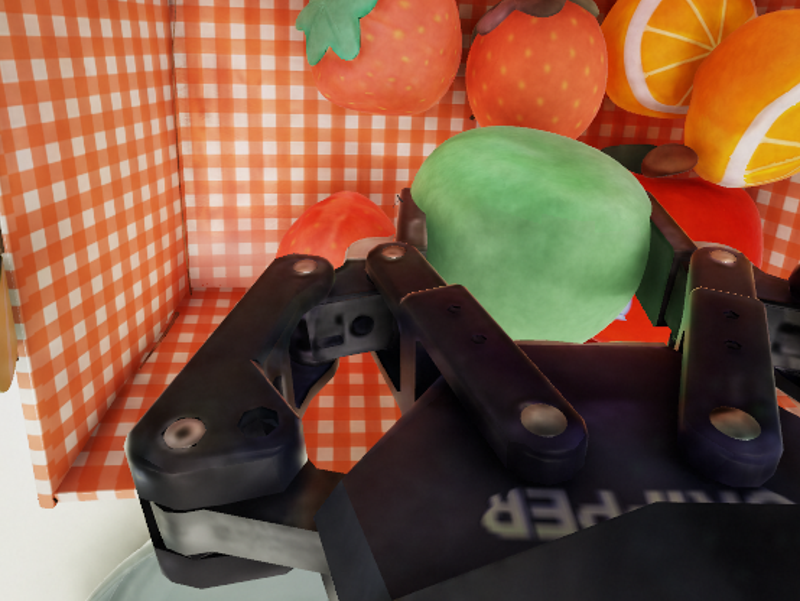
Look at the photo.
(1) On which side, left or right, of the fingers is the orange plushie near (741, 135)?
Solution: right
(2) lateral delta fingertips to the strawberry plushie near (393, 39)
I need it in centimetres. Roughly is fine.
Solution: 4 cm left
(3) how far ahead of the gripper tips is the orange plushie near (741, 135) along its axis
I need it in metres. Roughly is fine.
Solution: 0.02 m
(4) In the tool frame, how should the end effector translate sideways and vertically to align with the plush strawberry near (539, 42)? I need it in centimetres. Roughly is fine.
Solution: 1 cm right, 4 cm up
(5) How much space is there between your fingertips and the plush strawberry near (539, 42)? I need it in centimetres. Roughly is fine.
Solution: 6 cm
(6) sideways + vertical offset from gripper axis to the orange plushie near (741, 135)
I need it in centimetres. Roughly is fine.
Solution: 7 cm right, 2 cm up
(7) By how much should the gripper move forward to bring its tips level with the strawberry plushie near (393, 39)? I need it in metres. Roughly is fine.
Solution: 0.03 m
